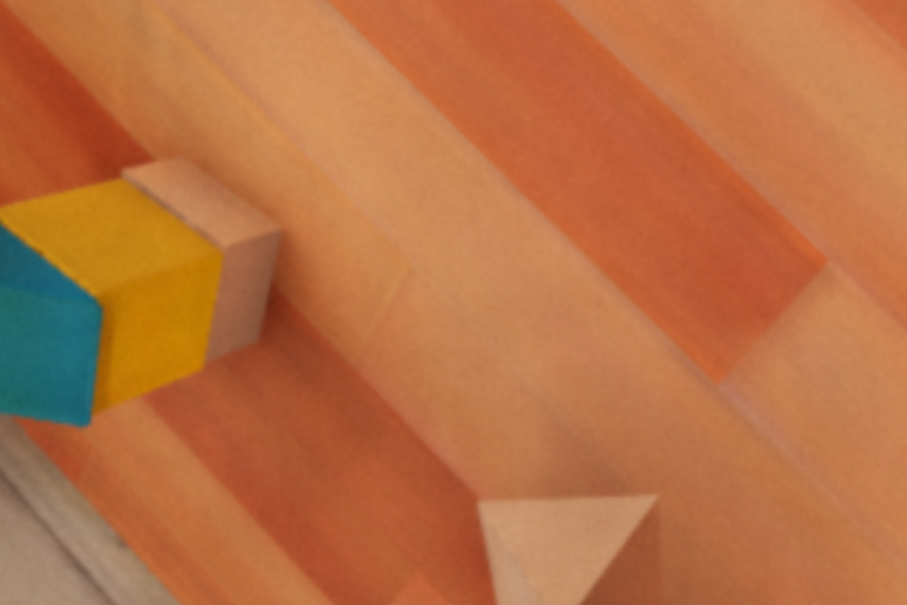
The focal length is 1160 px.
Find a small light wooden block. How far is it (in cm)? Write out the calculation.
Position in the image: (257, 251)
Endpoints: (181, 156), (259, 332)
Size in the image = sqrt((259 - 181)**2 + (332 - 156)**2) = 193 px
True size ~ 3.9 cm
Distance = focal length * true size / size in the image = 1160 * 3.9 / 193 = 23.4 cm
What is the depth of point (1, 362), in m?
0.20
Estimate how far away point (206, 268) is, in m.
0.22
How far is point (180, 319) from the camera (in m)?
0.22
